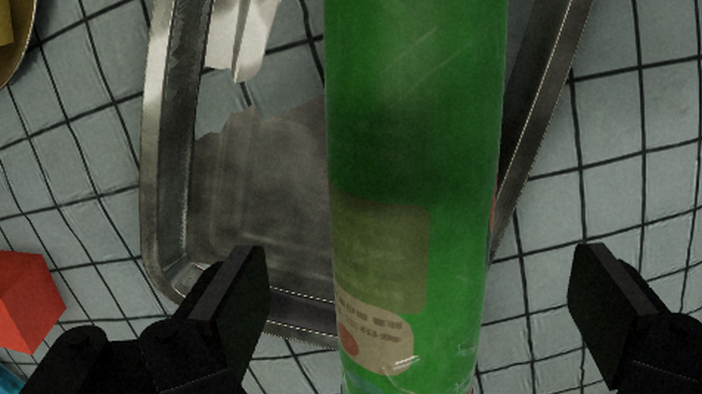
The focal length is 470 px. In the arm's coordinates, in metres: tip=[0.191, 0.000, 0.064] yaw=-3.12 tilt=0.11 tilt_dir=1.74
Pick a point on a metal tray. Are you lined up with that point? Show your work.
Metal tray: pixel (196, 202)
Spot straight below the gripper: (416, 217)
Error right in the picture ~ -0.114 m
Error up in the picture ~ -0.037 m, after correcting for the viewing angle (in raw pixels, the point is above the landing spot)
Picture right, in the arm's axes = (cos(yaw), sin(yaw)) = (cos(-3.12), sin(-3.12)) = (-1.000, -0.022)
Picture up, in the arm's axes = (-sin(yaw), cos(yaw)) = (0.022, -1.000)
Move = error right * picture right + error up * picture up = -0.114 * (-1.000, -0.022) + (-0.037) * (0.022, -1.000) = (0.113, 0.040) m
New position = tip + move = (0.191, 0.000) + (0.113, 0.040) = (0.304, 0.040) m
Distance to move = sqrt(0.113**2 + 0.040**2) = 0.120 m
Lined up (within 0.02 m)? 0.120 >= 0.02, so no
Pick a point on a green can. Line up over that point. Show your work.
Green can: pixel (398, 120)
Spot straight below the gripper: (416, 217)
Error right in the picture ~ -0.005 m
Error up in the picture ~ 0.033 m
Picture right, in the arm's axes = (cos(yaw), sin(yaw)) = (cos(-3.12), sin(-3.12)) = (-1.000, -0.022)
Picture up, in the arm's axes = (-sin(yaw), cos(yaw)) = (0.022, -1.000)
Move = error right * picture right + error up * picture up = -0.005 * (-1.000, -0.022) + 0.033 * (0.022, -1.000) = (0.006, -0.033) m
New position = tip + move = (0.191, 0.000) + (0.006, -0.033) = (0.197, -0.033) m
Distance to move = sqrt(0.006**2 + (-0.033)**2) = 0.034 m
Lined up already (within 0.02 m)? 0.034 >= 0.02, so no
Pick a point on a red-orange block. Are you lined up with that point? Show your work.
Red-orange block: pixel (21, 284)
Spot straight below the gripper: (416, 217)
Error right in the picture ~ -0.252 m
Error up in the picture ~ -0.087 m
Picture right, in the arm's axes = (cos(yaw), sin(yaw)) = (cos(-3.12), sin(-3.12)) = (-1.000, -0.022)
Picture up, in the arm's axes = (-sin(yaw), cos(yaw)) = (0.022, -1.000)
Move = error right * picture right + error up * picture up = -0.252 * (-1.000, -0.022) + (-0.087) * (0.022, -1.000) = (0.250, 0.093) m
New position = tip + move = (0.191, 0.000) + (0.250, 0.093) = (0.441, 0.093) m
Distance to move = sqrt(0.250**2 + 0.093**2) = 0.267 m
Lined up (within 0.02 m)? 0.267 >= 0.02, so no
